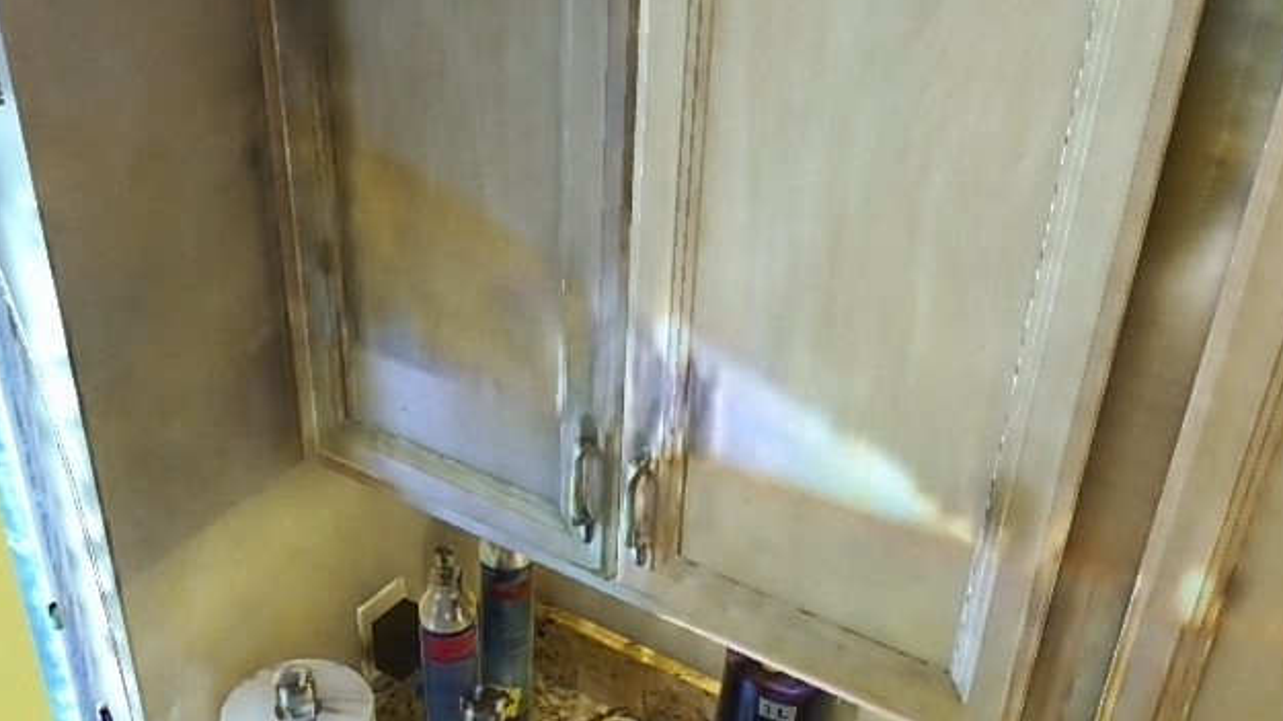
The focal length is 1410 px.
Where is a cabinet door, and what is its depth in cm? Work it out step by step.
Pixel: (922, 315)
Opposite edges: (638, 39), (1159, 173)
Size in the image = sqrt((1159 - 638)**2 + (173 - 39)**2) = 538 px
Actual size ~ 34.8 cm
Depth = focal length * actual size / size in the image = 1410 * 34.8 / 538 = 91.2 cm
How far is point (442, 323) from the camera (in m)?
1.176
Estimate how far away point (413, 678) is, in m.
1.648
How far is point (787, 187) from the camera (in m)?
0.943
